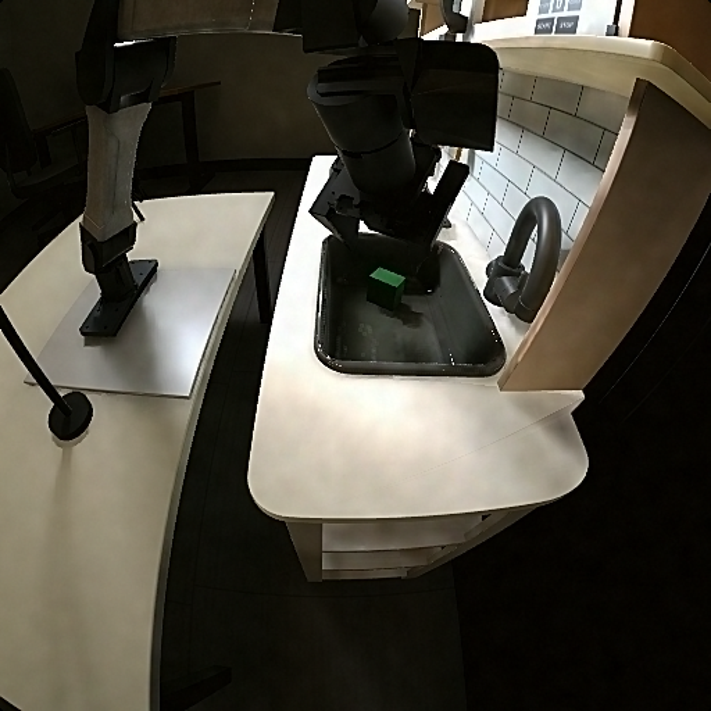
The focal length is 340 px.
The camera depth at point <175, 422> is 36.1 cm.
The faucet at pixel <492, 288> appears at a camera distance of 35.3 cm.
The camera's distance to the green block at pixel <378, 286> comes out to 41.6 cm.
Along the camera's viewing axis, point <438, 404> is 26.2 cm out.
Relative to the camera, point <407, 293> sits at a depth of 46.0 cm.
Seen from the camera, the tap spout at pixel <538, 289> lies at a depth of 22.8 cm.
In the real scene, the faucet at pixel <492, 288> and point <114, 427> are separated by 47.2 cm, point to point.
